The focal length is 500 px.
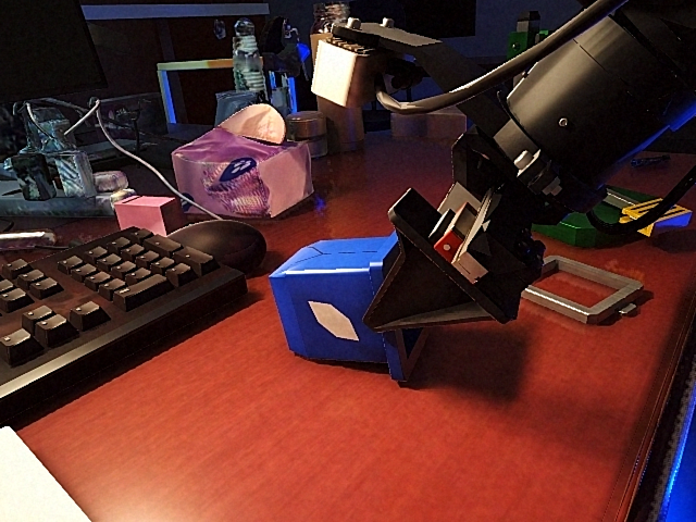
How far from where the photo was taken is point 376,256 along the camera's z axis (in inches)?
9.44

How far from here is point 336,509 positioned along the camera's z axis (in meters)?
0.195

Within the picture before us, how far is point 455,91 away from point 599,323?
213 mm

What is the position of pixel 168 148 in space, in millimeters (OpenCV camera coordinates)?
(-311, -195, 859)

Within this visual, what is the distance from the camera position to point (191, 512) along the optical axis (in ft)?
0.651

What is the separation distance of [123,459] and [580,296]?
283 mm

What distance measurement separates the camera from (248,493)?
0.205 m

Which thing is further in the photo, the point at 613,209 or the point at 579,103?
the point at 613,209

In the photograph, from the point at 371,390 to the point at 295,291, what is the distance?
0.066 meters

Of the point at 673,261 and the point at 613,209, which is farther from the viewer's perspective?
the point at 613,209

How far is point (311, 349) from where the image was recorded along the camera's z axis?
280 millimetres

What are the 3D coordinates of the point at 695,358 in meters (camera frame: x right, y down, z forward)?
(0.188, 0.053, 0.270)

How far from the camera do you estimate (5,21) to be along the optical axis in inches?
18.79

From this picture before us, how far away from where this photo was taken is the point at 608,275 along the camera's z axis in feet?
1.095

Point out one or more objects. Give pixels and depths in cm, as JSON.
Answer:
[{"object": "black keyboard", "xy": [77, 299], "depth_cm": 32.9}, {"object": "ribbed bottle", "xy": [245, 78], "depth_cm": 93.4}, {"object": "pink tissue box", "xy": [230, 184], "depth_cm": 50.3}]

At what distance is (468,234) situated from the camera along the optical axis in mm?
176

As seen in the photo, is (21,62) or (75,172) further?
(75,172)

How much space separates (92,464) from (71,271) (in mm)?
175
